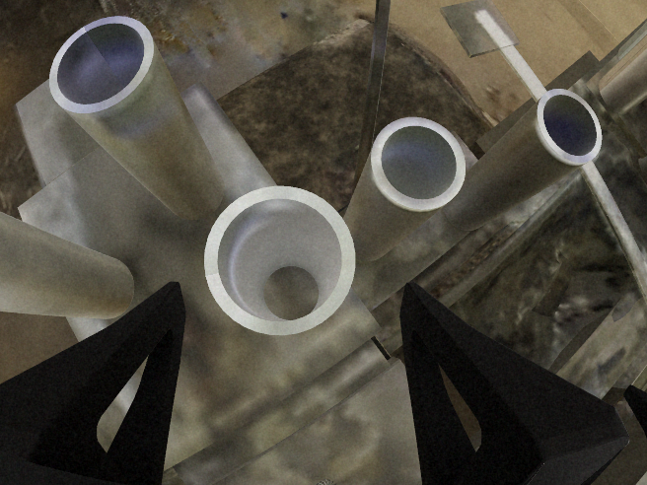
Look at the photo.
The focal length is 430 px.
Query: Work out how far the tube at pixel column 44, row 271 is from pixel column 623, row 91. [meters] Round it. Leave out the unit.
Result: 0.53
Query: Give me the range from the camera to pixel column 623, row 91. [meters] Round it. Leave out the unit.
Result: 0.37
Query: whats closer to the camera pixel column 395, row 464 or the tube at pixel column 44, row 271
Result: tube at pixel column 44, row 271
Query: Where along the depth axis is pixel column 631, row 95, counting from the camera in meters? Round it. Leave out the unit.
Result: 0.36
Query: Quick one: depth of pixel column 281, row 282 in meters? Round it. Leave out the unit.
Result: 0.29
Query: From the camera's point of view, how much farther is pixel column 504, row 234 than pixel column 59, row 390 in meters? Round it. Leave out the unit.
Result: 0.33
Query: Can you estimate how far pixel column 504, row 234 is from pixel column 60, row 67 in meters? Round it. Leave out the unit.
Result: 0.38
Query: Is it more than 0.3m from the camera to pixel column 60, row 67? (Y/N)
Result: N
